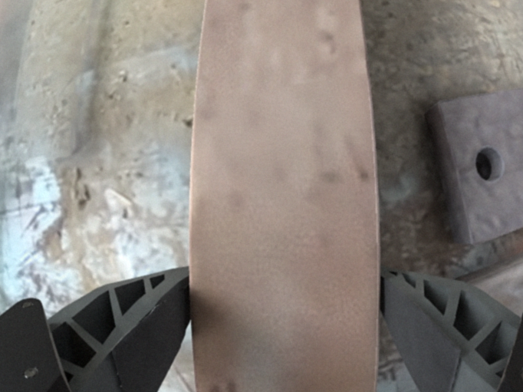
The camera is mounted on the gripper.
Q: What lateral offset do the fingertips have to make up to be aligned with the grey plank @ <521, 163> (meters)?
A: Roughly 0.118 meters to the right for the grey plank @ <521, 163>.
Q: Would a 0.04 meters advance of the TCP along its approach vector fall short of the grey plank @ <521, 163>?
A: no
